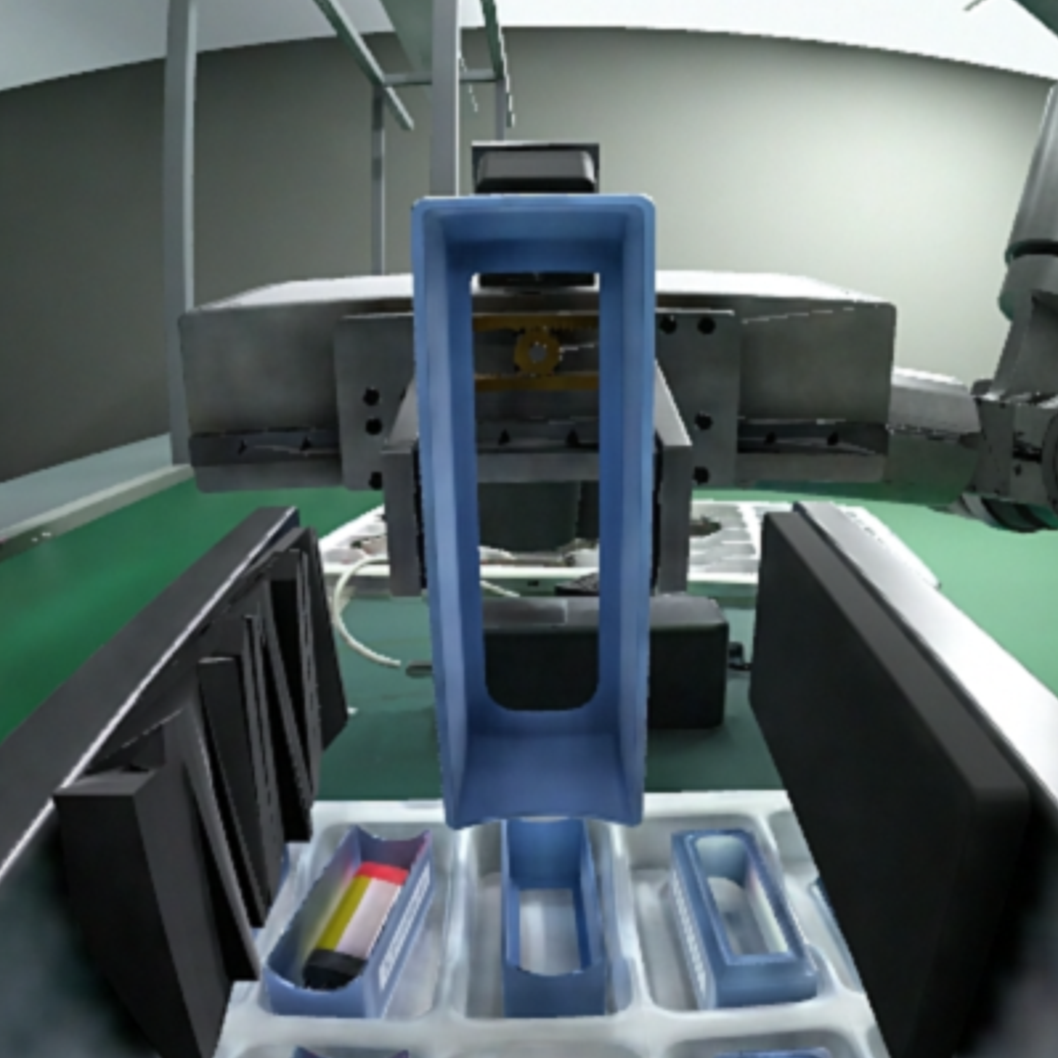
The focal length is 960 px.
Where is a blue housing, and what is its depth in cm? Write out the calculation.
Pixel: (483, 772)
Edges: (532, 193), (532, 816)
Apparent size = 816 - 193 = 623 px
Actual size ~ 8.4 cm
Distance = focal length * actual size / apparent size = 960 * 8.4 / 623 = 12.9 cm
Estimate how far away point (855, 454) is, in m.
0.212
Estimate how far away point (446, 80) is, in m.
1.316
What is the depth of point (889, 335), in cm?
20.5
